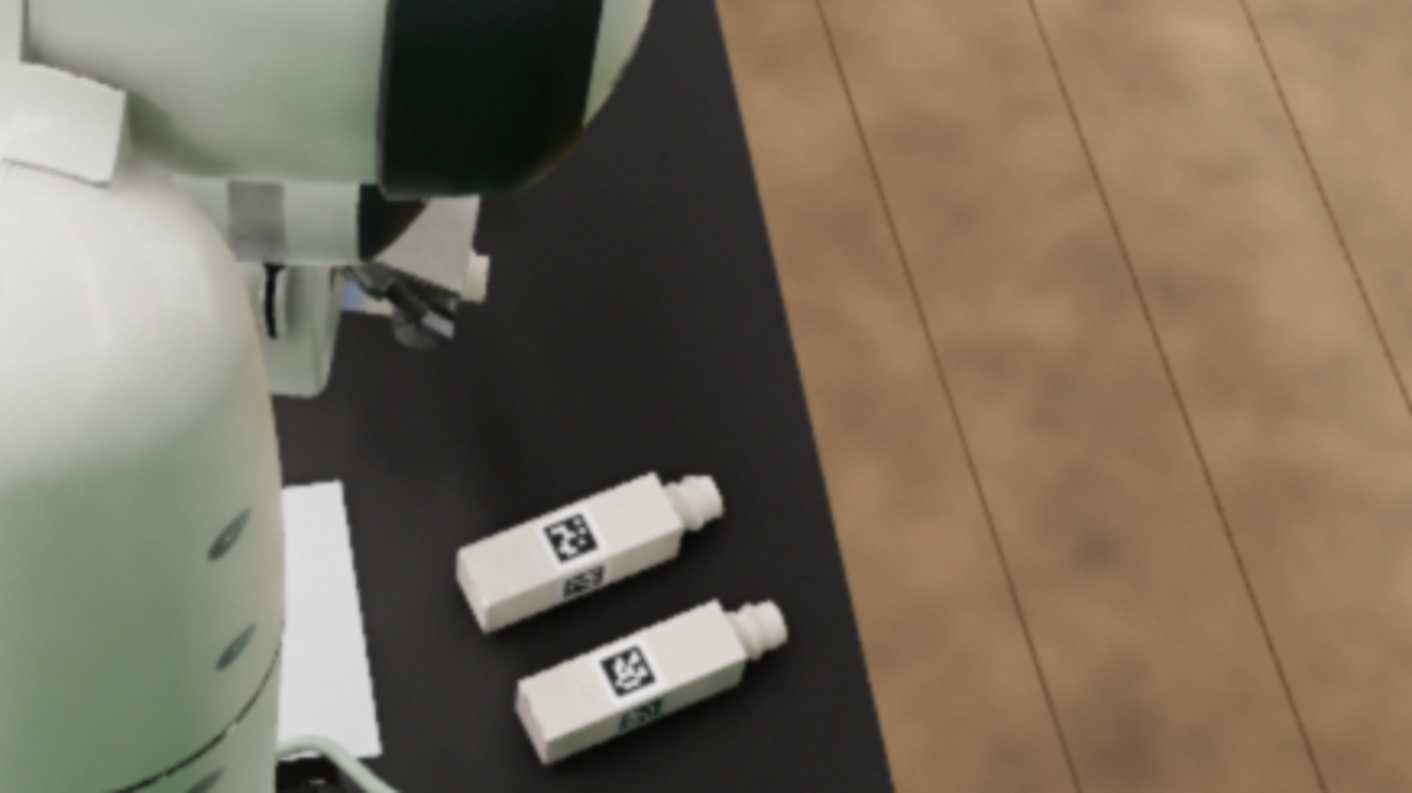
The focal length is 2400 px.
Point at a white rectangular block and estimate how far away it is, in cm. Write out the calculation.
Location: (668, 655)
Opposite edges: (524, 727), (781, 618)
Size in the image = sqrt((781 - 524)^2 + (727 - 618)^2) = 279 px
Actual size: about 12.8 cm
Depth = focal length * actual size / size in the image = 2400 * 12.8 / 279 = 110.1 cm
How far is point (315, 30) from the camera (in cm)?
42.5
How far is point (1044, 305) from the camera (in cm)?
204.6
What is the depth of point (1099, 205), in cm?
208.6
